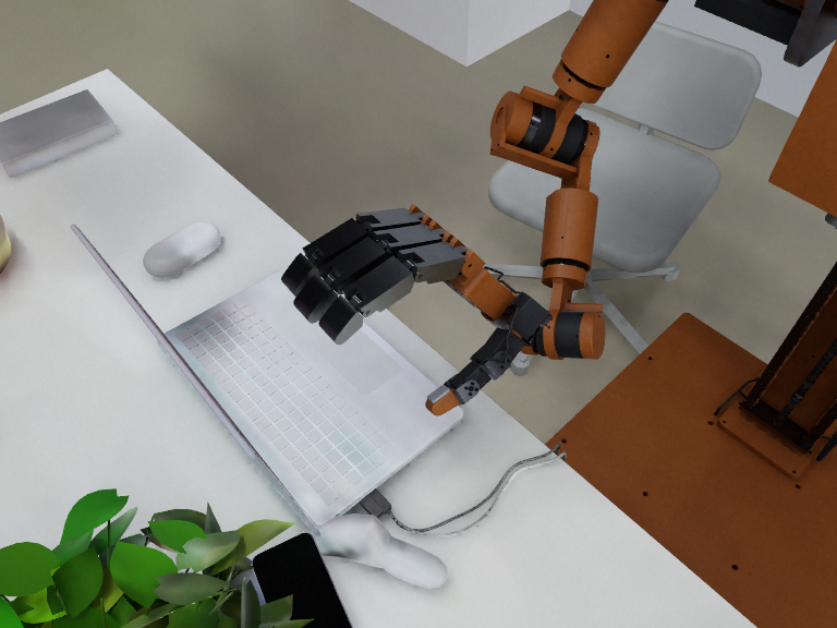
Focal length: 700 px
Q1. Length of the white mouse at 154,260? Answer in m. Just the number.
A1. 0.126

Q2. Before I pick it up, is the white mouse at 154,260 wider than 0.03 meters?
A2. Yes.

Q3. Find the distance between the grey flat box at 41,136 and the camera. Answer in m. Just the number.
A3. 1.251

